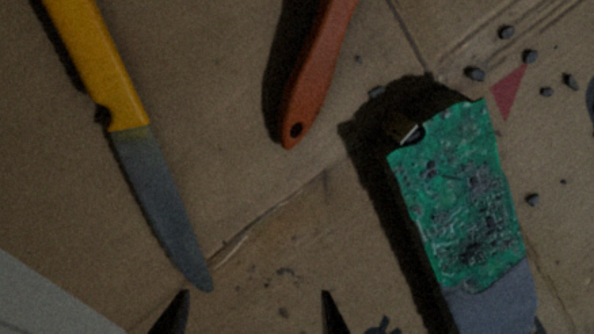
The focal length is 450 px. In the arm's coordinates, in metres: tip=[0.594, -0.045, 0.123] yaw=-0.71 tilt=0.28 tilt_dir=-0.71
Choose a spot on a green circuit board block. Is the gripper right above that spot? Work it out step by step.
Green circuit board block: at (478, 207)
Where the gripper would land: (204, 128)
Gap right in the image ≈ 0.171 m
Gap up in the image ≈ -0.064 m
Image right, in the arm's axes = (cos(yaw), sin(yaw)) = (cos(-0.71), sin(-0.71)) = (0.758, -0.652)
Image up, in the arm's axes = (-sin(yaw), cos(yaw)) = (0.652, 0.758)
Move = gap right * image right + gap up * image up = 0.171 * (0.758, -0.652) + (-0.064) * (0.652, 0.758) = (0.088, -0.160) m
New position = tip + move = (0.594, -0.045) + (0.088, -0.160) = (0.682, -0.205) m
Length of the move = sqrt(0.088^2 + (-0.160)^2) = 0.183 m
Lined up (within 0.02 m)? 0.183 >= 0.02, so no
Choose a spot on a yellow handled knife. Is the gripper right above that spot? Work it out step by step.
Yellow handled knife: at (160, 197)
Where the gripper would land: (204, 128)
Gap right in the image ≈ -0.028 m
Gap up in the image ≈ -0.038 m
Image right, in the arm's axes = (cos(yaw), sin(yaw)) = (cos(-0.71), sin(-0.71)) = (0.758, -0.652)
Image up, in the arm's axes = (-sin(yaw), cos(yaw)) = (0.652, 0.758)
Move = gap right * image right + gap up * image up = -0.028 * (0.758, -0.652) + (-0.038) * (0.652, 0.758) = (-0.046, -0.011) m
New position = tip + move = (0.594, -0.045) + (-0.046, -0.011) = (0.548, -0.056) m
Length of the move = sqrt((-0.046)^2 + (-0.011)^2) = 0.047 m
Lined up (within 0.02 m)? 0.047 >= 0.02, so no
